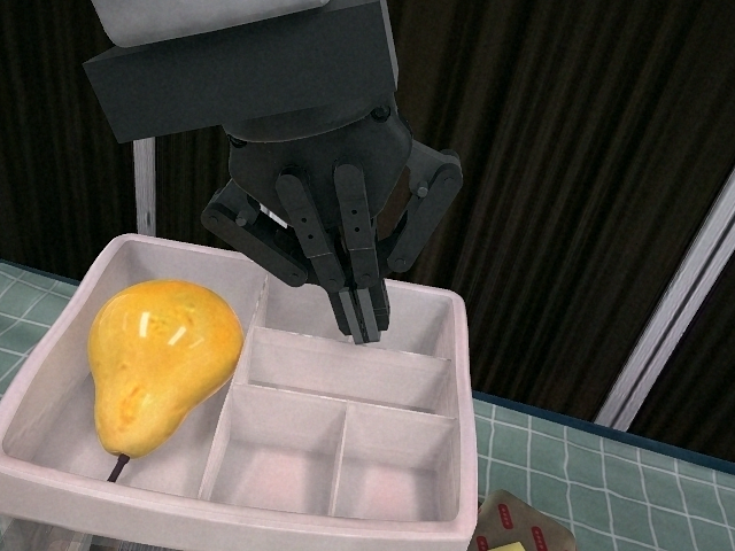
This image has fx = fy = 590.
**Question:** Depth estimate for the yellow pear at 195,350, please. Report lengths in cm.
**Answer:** Approx. 28.8cm.

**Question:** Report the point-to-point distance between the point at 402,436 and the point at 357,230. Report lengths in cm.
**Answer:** Approx. 11.3cm.

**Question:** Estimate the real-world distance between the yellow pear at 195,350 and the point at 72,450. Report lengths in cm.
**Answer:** Approx. 7.9cm.

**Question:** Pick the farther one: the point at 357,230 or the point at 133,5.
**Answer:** The point at 357,230.

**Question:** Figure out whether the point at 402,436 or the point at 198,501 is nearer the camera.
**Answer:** The point at 198,501.

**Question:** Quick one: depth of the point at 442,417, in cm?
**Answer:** Approx. 29.7cm.

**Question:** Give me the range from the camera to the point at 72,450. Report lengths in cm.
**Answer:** Approx. 29.2cm.

